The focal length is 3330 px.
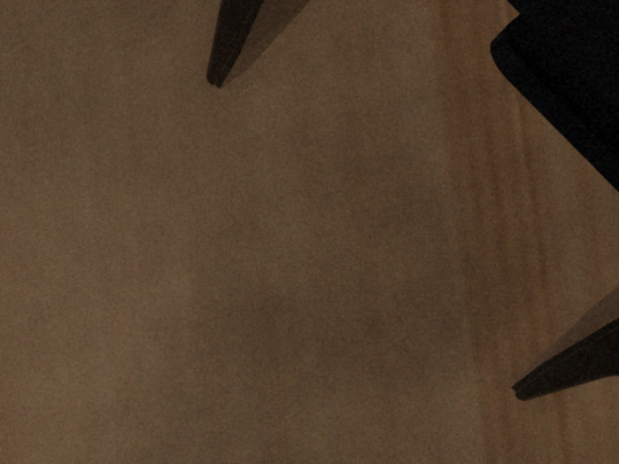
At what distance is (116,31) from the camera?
1.849ft

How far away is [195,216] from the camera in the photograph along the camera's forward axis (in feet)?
1.82

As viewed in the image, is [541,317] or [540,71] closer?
[540,71]

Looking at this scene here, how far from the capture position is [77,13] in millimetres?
565

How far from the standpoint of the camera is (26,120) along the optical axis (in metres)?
0.56

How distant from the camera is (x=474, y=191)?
1.822 feet

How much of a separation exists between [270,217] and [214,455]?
1.62 inches

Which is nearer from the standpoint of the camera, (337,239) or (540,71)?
(540,71)

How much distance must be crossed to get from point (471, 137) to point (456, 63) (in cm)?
1.3

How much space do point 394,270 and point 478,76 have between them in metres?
0.04

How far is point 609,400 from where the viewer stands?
1.791 feet

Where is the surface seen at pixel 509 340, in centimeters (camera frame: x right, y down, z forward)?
(3.3, 1.8, 54.9)

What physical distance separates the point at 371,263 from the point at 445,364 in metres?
0.02

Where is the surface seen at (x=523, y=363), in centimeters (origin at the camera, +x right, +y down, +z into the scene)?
(3.5, 2.2, 54.8)

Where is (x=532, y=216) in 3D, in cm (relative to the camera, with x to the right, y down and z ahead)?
(3.7, -0.3, 55.4)

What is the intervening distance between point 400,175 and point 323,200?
1.4 cm

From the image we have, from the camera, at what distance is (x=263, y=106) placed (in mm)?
560

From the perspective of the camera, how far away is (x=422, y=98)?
1.836ft

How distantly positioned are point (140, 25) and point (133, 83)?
1.0 centimetres

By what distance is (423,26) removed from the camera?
0.56 meters

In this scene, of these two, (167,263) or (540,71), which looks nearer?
(540,71)
